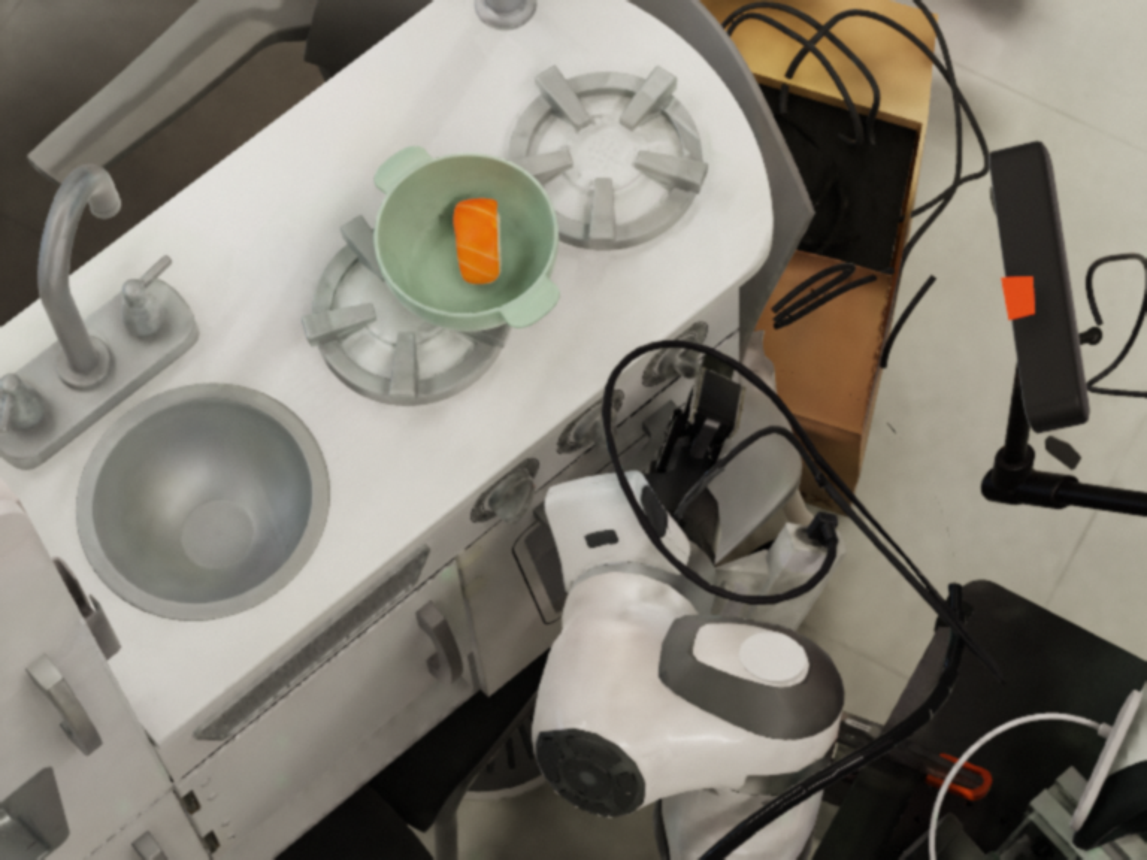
[request] How far away from the viewer does the tap knob near (24, 409) sit (m)? No need to be exact.
[reply] 2.0 m
[request] What is the depth value of the tap spout near (100, 184) (m)? No need to be exact.
[reply] 1.9 m
[request] Does the sink basin near (236, 530) measure wider than 0.1 m across?
[reply] yes
